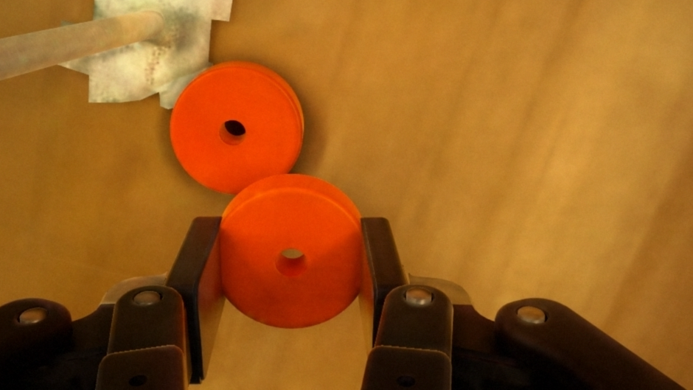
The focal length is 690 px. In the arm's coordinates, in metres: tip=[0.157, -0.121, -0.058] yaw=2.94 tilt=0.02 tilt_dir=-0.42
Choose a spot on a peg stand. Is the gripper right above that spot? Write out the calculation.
Peg stand: at (137, 29)
Where the gripper would land: (298, 192)
Offset right in the image: about -0.039 m
Offset up in the image: about 0.051 m
Image right, in the arm's axes = (cos(yaw), sin(yaw)) = (cos(2.94), sin(2.94)) = (-0.980, 0.200)
Image up, in the arm's axes = (-sin(yaw), cos(yaw)) = (-0.200, -0.980)
Move = offset right * image right + offset up * image up = -0.039 * (-0.980, 0.200) + 0.051 * (-0.200, -0.980) = (0.028, -0.058) m
Goal = tip + move = (0.157, -0.121) + (0.028, -0.058) = (0.185, -0.179) m
Distance to move = sqrt(0.028^2 + (-0.058)^2) = 0.064 m
Lined up (within 0.02 m)? 0.064 >= 0.02, so no
